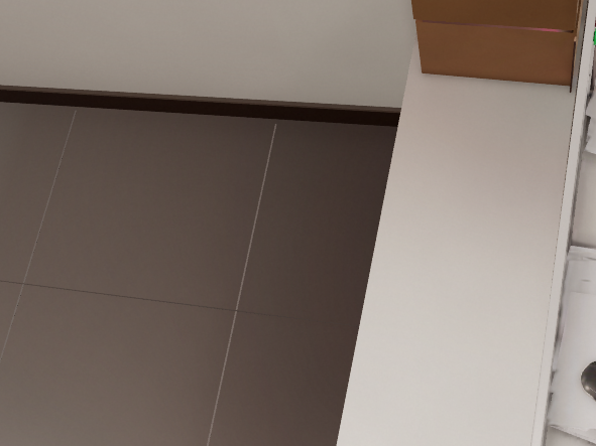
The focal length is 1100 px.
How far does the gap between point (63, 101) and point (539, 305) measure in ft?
5.52

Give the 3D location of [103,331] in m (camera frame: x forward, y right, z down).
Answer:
(2.843, -0.504, 0.283)

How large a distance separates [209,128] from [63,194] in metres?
0.45

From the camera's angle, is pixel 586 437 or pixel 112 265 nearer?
pixel 586 437

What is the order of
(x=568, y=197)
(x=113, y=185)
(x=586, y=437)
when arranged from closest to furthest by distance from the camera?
(x=568, y=197) → (x=586, y=437) → (x=113, y=185)

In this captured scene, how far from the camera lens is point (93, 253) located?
2947 millimetres

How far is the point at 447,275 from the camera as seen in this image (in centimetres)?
201.4

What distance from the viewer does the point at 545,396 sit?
4.526ft

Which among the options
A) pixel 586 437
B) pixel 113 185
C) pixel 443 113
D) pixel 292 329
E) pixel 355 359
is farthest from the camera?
pixel 113 185

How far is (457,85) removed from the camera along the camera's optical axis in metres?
2.18

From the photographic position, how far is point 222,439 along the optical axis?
2.67 metres

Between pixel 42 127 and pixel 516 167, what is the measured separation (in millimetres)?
1572

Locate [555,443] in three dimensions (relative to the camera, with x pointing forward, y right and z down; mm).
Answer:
(1863, 412, 356)

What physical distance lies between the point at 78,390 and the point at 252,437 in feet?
1.55

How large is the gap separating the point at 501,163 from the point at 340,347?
0.80 m

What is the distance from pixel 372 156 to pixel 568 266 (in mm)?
1065

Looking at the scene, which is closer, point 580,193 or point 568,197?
point 568,197

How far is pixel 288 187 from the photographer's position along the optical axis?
293.5 cm

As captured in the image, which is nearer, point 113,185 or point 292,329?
point 292,329

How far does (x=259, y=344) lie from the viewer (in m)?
2.76

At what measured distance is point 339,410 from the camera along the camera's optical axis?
265.9cm

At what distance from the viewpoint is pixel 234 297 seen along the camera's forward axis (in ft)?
9.27

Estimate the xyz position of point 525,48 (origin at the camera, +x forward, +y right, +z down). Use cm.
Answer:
(205.6, 41.2, -31.9)
